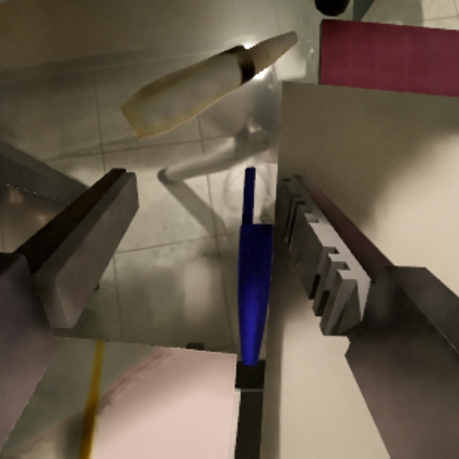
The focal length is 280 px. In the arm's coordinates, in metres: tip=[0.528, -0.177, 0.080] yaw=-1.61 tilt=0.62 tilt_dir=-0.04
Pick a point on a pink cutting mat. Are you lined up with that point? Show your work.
Pink cutting mat: at (406, 69)
Spot straight below the gripper: (209, 201)
Gap right in the image ≈ 0.067 m
Gap up in the image ≈ 0.050 m
Image right, in the arm's axes = (cos(yaw), sin(yaw)) = (cos(-1.61), sin(-1.61)) = (-0.039, -0.999)
Image up, in the arm's axes = (-sin(yaw), cos(yaw)) = (0.999, -0.039)
Move = gap right × image right + gap up × image up = 0.067 × (-0.039, -0.999) + 0.050 × (0.999, -0.039) = (0.047, -0.069) m
Goal = tip + move = (0.528, -0.177) + (0.047, -0.069) = (0.575, -0.246) m
Length of the move = √(0.047² + (-0.069)²) = 0.083 m
Lined up (within 0.02 m)? 0.083 ≥ 0.02, so no
